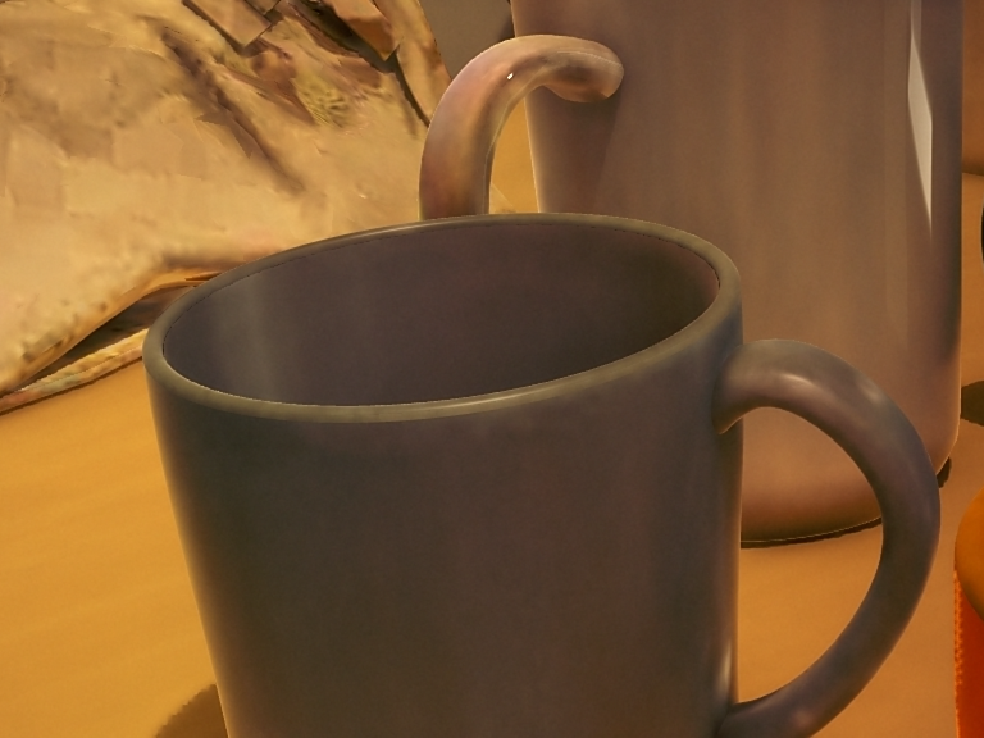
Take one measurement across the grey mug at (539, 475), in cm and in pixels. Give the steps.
Physical span ≈ 10.6 cm
Edge pixels: (164, 475), (935, 475)
Apparent span = 935 - 164 = 771 px
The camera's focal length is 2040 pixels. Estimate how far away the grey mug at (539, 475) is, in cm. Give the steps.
Distance from the camera = focal length × physical span / apparent span = 2040 × 10.6 / 771 = 28.0 cm
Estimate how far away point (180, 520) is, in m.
0.297
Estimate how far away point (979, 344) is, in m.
0.504
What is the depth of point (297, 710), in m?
0.289
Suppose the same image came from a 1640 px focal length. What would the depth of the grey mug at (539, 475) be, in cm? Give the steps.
Distance from the camera = focal length × physical span / apparent span = 1640 × 10.6 / 771 = 22.5 cm
